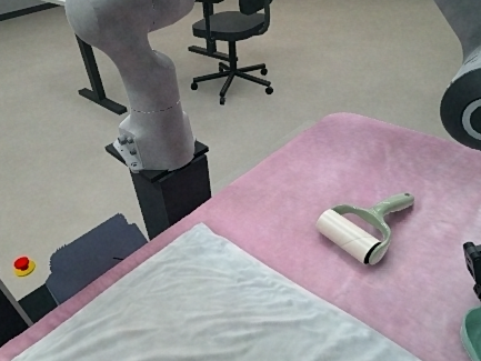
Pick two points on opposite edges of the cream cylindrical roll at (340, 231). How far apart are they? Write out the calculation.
Physical size: about 9.6 cm
Edges: (319, 217), (368, 250)
Apparent size = sqrt((368 - 319)^2 + (250 - 217)^2) = 59 px
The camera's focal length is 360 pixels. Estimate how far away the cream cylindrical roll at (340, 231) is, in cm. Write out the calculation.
Distance = focal length * physical size / apparent size = 360 * 9.6 / 59 = 58.6 cm
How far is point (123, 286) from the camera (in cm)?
59.0
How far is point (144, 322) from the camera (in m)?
0.536
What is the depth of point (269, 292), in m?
0.560
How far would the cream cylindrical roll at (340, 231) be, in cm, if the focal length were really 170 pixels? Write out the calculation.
Distance = focal length * physical size / apparent size = 170 * 9.6 / 59 = 27.7 cm
